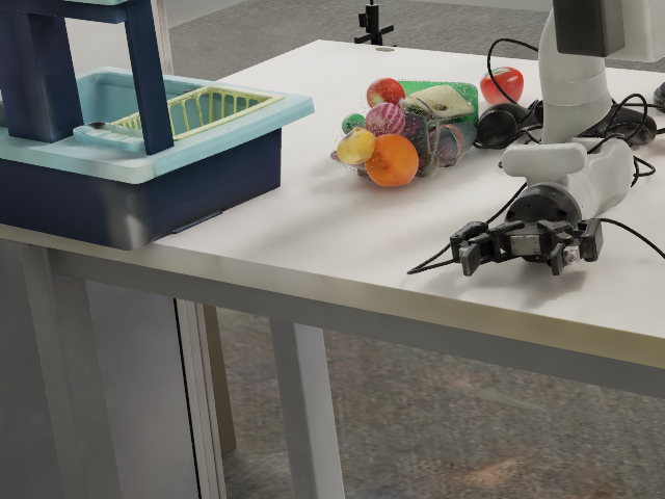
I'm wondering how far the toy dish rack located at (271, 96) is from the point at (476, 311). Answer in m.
around 0.53 m
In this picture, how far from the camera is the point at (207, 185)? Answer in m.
around 2.62 m
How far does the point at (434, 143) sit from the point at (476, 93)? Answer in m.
around 0.15 m
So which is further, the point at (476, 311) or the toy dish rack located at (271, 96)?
the toy dish rack located at (271, 96)
